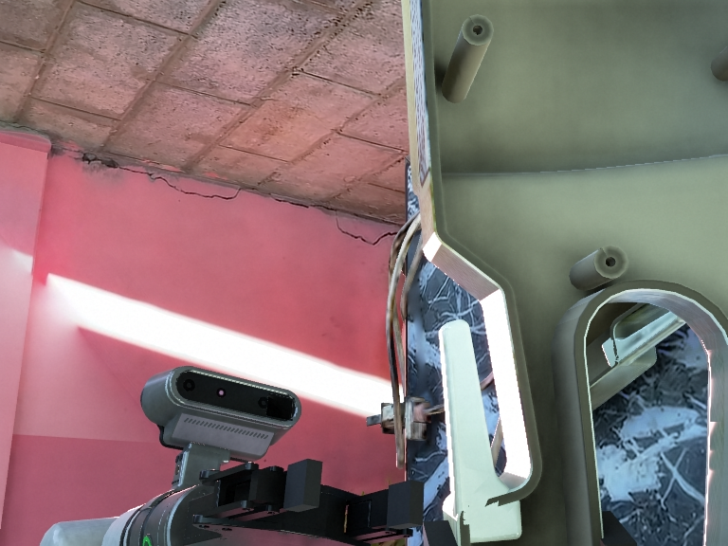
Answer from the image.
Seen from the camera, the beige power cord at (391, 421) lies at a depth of 57 cm.
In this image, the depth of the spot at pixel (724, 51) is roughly 22 cm.
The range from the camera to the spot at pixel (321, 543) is 39 cm.
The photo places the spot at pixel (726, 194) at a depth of 21 cm.
